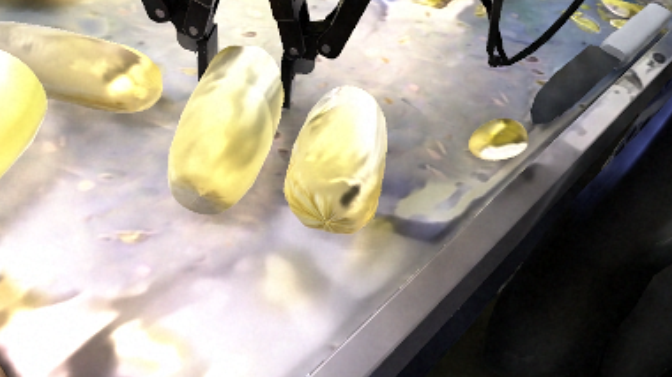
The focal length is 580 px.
the pale yellow rounded cylinder at <223, 107> width estimate (inches)	2
greater camera distance (the pale yellow rounded cylinder at <223, 107>, the leaf scrap at <483, 144>)	leaf scrap
straight-line distance the pale yellow rounded cylinder at <223, 107> to the knife at <614, 57> (inches)	13
viewer distance to the knife at <614, 57> (inches)	18
